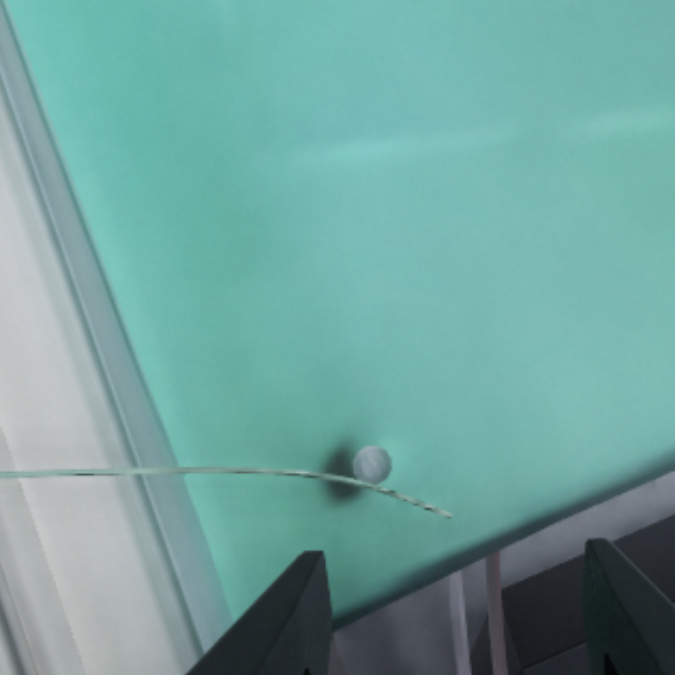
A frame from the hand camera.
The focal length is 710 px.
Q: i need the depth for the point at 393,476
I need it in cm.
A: 13.9 centimetres
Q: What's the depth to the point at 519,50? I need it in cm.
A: 13.8 centimetres
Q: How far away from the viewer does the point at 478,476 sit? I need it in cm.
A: 13.7 centimetres
